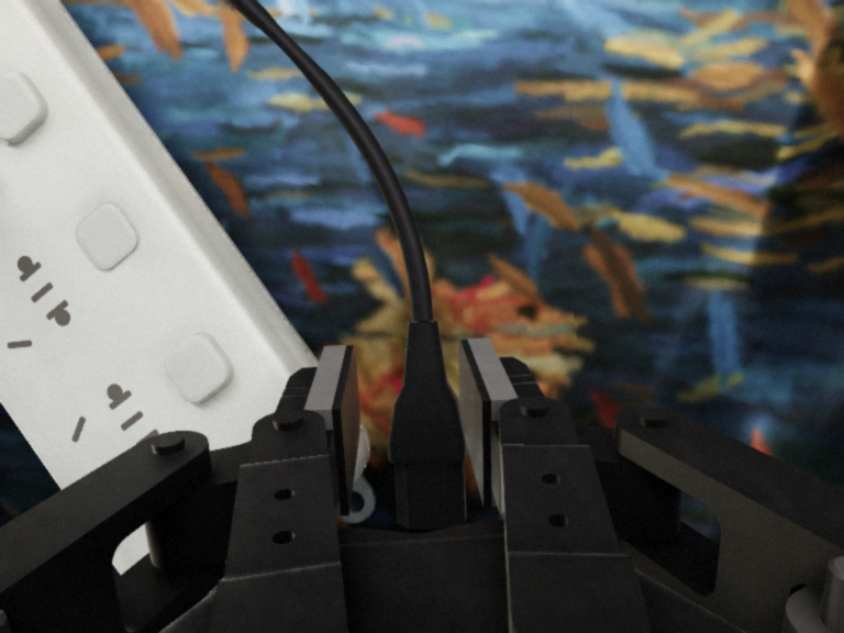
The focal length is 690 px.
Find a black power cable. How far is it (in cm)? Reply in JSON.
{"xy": [414, 252], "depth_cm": 18.7}
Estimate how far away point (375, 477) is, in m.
0.201
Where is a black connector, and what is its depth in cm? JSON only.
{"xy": [424, 446], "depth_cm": 18.4}
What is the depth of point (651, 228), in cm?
18.5
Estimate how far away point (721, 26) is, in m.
0.179
